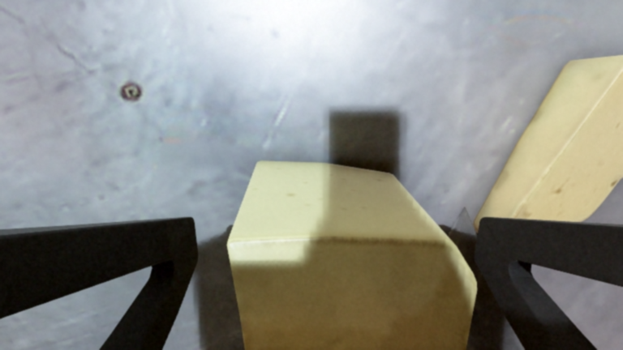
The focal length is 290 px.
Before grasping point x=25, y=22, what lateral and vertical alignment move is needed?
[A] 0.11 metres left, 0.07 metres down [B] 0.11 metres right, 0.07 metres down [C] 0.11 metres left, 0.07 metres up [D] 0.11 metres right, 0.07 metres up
C

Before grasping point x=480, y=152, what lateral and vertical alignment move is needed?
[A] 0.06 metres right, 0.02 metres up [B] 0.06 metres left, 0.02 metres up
A

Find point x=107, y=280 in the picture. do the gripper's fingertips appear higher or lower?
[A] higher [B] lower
A

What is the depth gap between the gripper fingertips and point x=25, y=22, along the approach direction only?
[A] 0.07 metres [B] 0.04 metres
B

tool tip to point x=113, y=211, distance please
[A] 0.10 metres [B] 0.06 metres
A

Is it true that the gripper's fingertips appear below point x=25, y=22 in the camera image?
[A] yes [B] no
A

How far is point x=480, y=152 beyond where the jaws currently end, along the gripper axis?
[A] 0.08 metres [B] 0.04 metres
B

